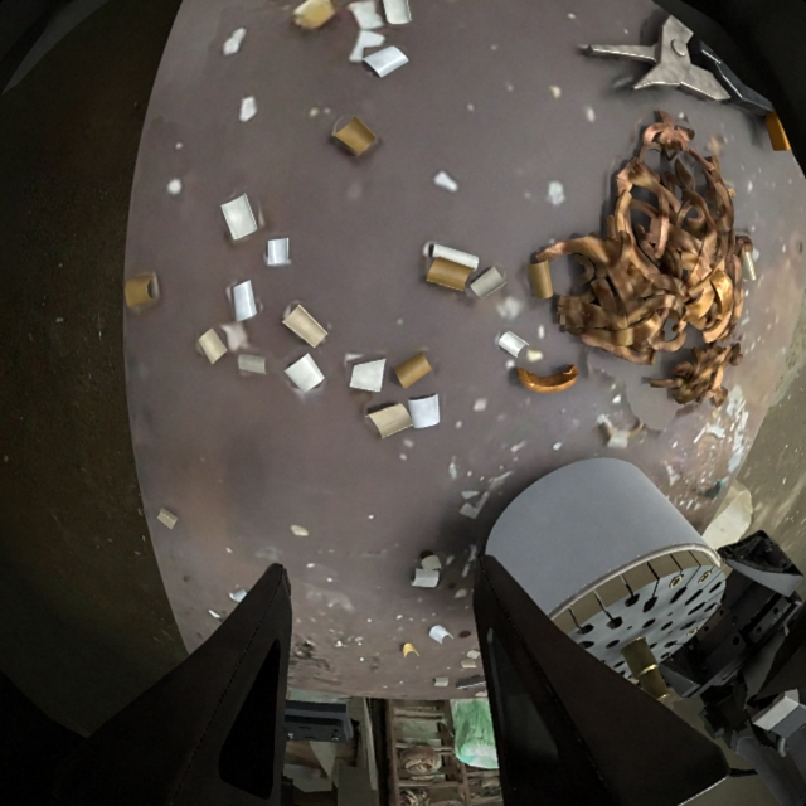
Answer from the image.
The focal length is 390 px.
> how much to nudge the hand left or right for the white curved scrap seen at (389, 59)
0.5 cm to the right
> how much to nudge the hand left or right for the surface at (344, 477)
2.3 cm to the left
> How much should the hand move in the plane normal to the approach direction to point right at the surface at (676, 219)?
14.8 cm to the right and 9.8 cm up
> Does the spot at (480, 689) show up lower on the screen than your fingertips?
yes
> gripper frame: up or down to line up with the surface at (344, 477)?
down
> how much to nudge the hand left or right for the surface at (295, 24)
4.1 cm to the left
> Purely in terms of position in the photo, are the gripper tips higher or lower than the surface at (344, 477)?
lower
